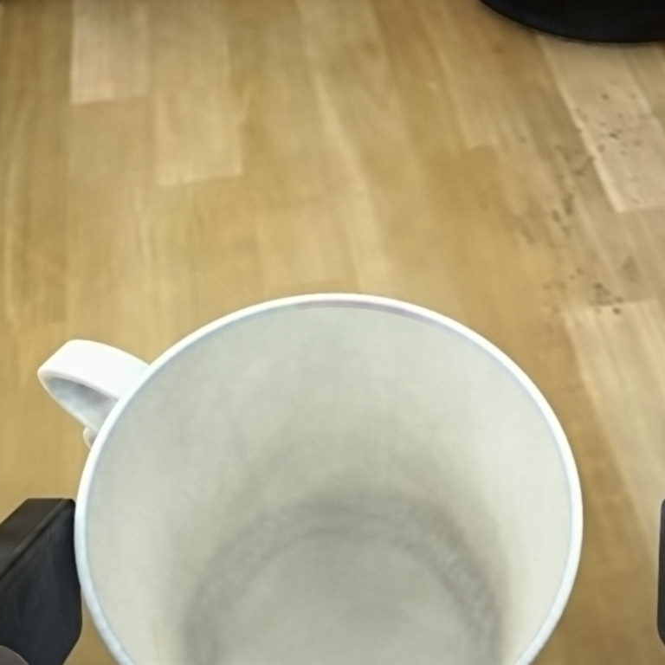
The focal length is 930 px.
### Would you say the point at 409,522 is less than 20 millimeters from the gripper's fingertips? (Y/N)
N

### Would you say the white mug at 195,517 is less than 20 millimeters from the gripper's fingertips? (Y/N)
N

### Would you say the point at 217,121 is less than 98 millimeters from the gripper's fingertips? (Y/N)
N

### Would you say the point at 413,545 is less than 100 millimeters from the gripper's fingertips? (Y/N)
Y

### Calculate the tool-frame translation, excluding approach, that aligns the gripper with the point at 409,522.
right by 9 millimeters, down by 16 millimeters

